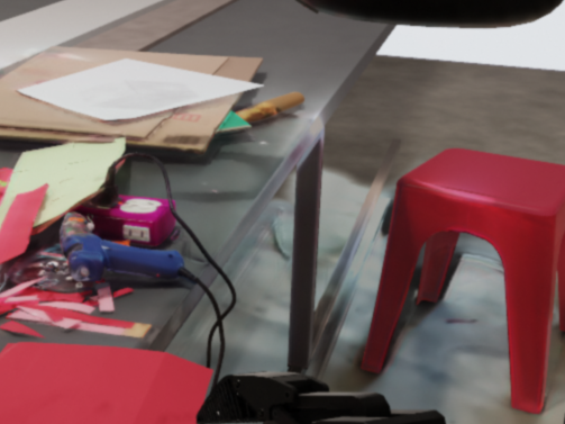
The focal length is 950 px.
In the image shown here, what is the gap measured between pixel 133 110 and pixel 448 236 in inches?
47.61

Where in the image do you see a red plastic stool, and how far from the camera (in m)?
[548, 227], 1.862 m

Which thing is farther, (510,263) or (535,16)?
(510,263)

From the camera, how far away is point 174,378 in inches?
29.25

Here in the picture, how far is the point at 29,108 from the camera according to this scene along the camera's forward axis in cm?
132.4

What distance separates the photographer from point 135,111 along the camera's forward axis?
4.250 ft

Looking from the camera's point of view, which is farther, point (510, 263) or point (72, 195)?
point (510, 263)

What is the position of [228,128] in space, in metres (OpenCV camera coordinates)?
(-0.073, -0.113, 1.294)

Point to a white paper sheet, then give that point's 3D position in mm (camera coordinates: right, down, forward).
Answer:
[158, 84], at (-186, -191, 1436)

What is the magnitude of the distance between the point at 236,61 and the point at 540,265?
0.741 m

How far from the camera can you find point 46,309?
2.732ft

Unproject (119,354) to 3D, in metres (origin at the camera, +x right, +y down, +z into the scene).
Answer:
(-0.130, 0.114, 0.760)

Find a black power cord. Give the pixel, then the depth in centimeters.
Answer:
(209, 348), 99.4 centimeters

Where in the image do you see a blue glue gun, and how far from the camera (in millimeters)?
[75, 240], 877 millimeters

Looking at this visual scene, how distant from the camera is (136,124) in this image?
1.263 meters

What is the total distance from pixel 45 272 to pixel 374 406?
0.510 metres

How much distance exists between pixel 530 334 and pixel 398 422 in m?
1.551

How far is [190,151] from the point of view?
1200 mm

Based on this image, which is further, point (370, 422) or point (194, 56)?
point (194, 56)

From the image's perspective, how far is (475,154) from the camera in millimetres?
2167

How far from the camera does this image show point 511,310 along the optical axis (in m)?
1.927
